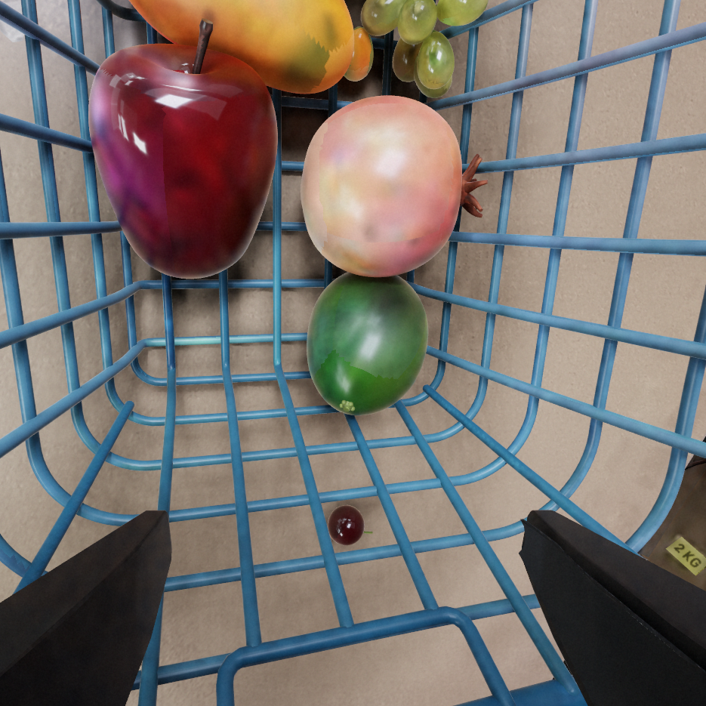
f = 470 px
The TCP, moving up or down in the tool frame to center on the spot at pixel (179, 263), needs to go 45 millimeters up.
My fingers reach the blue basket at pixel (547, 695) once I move 57 millimeters right, 66 millimeters down and 24 millimeters forward.
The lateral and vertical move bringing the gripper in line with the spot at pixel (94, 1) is 104 millimeters left and 155 millimeters up.
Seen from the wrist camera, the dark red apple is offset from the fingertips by 57 millimeters left.
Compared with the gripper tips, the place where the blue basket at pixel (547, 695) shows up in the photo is lower.
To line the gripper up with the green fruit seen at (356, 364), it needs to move 10 millimeters right.
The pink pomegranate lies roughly 130 millimeters from the fingertips.
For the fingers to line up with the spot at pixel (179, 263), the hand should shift 62 millimeters left.
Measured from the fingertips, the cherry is 203 millimeters away.
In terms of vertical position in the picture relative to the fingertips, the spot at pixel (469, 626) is further down.
